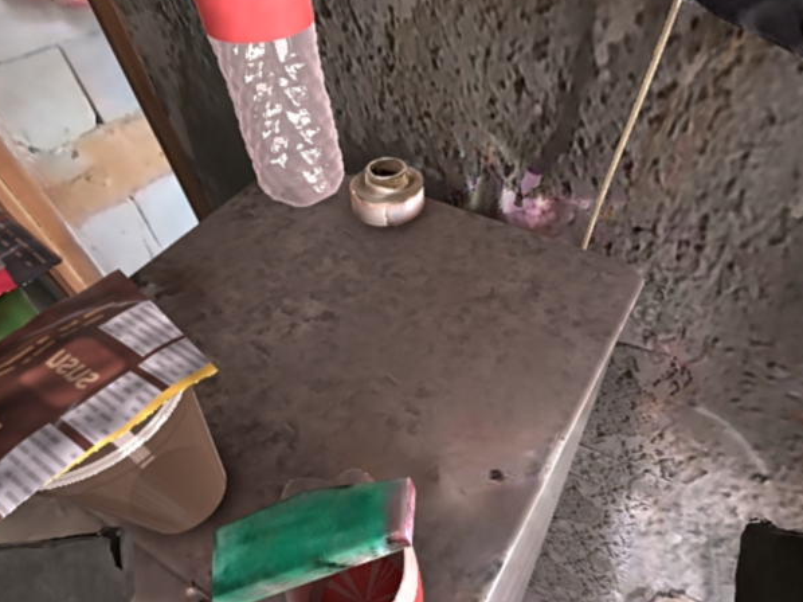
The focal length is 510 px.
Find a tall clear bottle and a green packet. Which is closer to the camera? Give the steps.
Tall clear bottle: pixel (279, 118), depth ≈ 32.8 cm
Green packet: pixel (316, 536), depth ≈ 13.4 cm
Compare the depths: 13.4 < 32.8
Answer: green packet
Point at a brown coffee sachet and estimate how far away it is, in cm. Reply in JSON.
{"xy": [97, 347], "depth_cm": 18.1}
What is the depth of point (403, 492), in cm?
14.2
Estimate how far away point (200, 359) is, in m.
0.18
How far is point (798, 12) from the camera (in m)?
0.20
